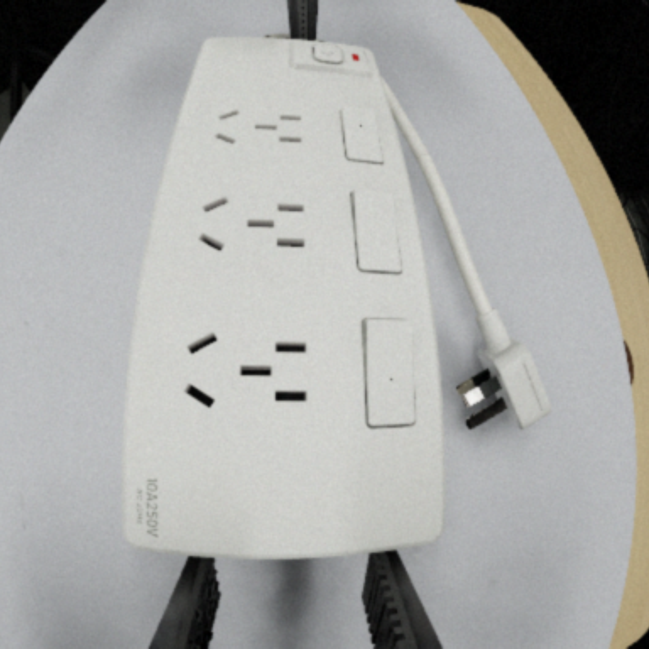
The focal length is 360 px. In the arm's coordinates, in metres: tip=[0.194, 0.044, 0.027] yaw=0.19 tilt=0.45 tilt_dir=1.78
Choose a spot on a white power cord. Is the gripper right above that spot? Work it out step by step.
White power cord: at (514, 364)
Spot straight below the gripper: (293, 531)
Offset right in the image ≈ 0.089 m
Offset up in the image ≈ 0.067 m
Image right, in the arm's axes = (cos(yaw), sin(yaw)) = (cos(0.19), sin(0.19)) = (0.982, 0.189)
Image up, in the arm's axes = (-sin(yaw), cos(yaw)) = (-0.189, 0.982)
Move = offset right × image right + offset up × image up = 0.089 × (0.982, 0.189) + 0.067 × (-0.189, 0.982) = (0.075, 0.083) m
Goal = tip + move = (0.194, 0.044) + (0.075, 0.083) = (0.269, 0.127) m
Length of the move = √(0.075² + 0.083²) = 0.112 m
Lined up (within 0.02 m)? 0.112 ≥ 0.02, so no
